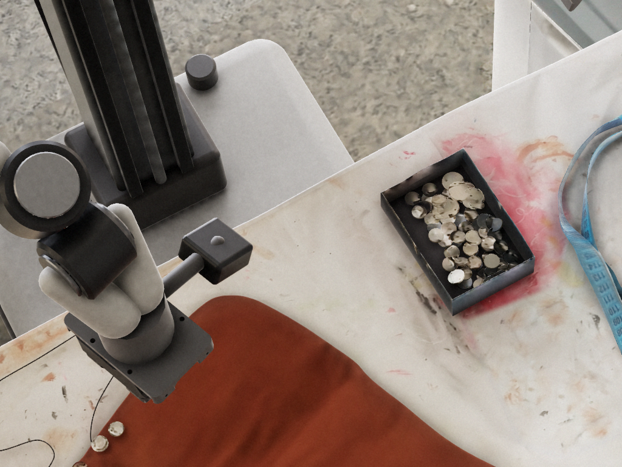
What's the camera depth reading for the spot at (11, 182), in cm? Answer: about 133 centimeters
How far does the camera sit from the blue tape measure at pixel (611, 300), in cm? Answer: about 161 centimeters
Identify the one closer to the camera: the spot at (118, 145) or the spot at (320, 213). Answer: the spot at (320, 213)
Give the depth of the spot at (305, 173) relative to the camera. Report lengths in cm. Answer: about 241 centimeters
